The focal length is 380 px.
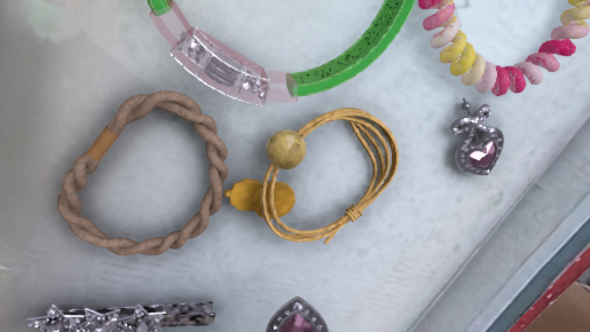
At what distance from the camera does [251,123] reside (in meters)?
0.131

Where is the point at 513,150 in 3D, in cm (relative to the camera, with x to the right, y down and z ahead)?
(9.3, -0.7, 16.0)

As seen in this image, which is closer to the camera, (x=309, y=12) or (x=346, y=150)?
(x=309, y=12)

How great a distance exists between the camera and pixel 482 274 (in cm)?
18.2

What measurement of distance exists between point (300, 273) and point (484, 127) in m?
0.097

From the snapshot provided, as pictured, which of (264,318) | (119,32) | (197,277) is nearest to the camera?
(119,32)

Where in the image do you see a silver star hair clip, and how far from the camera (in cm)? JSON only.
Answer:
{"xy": [131, 317], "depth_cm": 15.0}

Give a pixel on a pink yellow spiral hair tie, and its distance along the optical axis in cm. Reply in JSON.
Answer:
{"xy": [484, 77], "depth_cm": 12.9}

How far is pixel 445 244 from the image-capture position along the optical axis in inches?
7.11

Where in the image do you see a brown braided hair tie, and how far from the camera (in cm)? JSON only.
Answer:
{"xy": [71, 211], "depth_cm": 12.7}

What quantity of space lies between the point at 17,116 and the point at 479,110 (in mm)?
151

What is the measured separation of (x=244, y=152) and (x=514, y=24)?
0.339 ft

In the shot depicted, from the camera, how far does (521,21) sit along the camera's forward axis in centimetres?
13.0

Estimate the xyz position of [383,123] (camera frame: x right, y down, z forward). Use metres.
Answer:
(0.031, -0.015, 0.134)

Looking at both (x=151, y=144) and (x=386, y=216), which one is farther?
(x=386, y=216)

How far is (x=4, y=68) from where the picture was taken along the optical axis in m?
0.109

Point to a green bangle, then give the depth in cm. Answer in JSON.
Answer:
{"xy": [277, 85], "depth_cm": 11.0}

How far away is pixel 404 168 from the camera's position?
152 mm

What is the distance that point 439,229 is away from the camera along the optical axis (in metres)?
0.175

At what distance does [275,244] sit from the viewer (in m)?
0.159

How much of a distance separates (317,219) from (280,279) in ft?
0.117
